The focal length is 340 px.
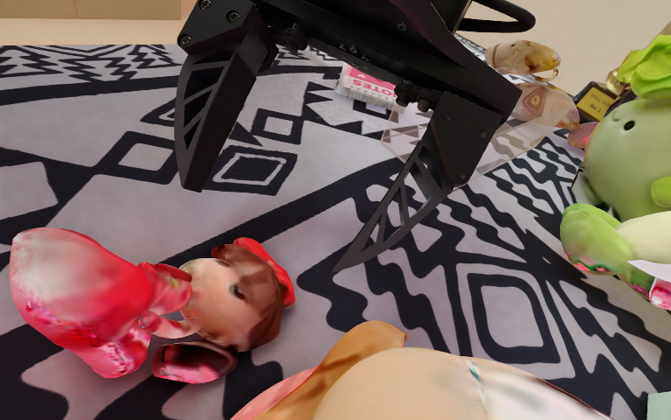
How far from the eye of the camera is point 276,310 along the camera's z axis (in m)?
0.168

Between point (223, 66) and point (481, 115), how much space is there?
117 millimetres

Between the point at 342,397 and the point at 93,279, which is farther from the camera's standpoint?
the point at 93,279

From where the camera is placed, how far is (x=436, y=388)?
0.221ft

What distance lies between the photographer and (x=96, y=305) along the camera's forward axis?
10.5 cm

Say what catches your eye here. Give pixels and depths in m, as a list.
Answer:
- doll (229, 312): 0.148 m
- green plush toy (585, 247): 0.255 m
- glossy tan lumpy figurine (527, 52): 0.449 m

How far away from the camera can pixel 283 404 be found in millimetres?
91

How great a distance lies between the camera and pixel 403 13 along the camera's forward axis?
13.1 centimetres

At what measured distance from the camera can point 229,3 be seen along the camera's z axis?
0.497ft

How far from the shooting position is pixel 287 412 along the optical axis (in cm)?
8.7

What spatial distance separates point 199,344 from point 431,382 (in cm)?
11.1

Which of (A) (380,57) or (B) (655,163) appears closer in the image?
(A) (380,57)

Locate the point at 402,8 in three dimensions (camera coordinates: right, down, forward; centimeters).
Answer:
(2.5, -7.7, 13.0)

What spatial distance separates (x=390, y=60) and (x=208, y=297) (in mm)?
131

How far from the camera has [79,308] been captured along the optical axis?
0.103 m

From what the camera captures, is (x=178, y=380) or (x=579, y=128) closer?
(x=178, y=380)

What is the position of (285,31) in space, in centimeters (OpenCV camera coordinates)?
(-2.5, -8.7, 16.6)

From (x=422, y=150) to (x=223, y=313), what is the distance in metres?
0.112
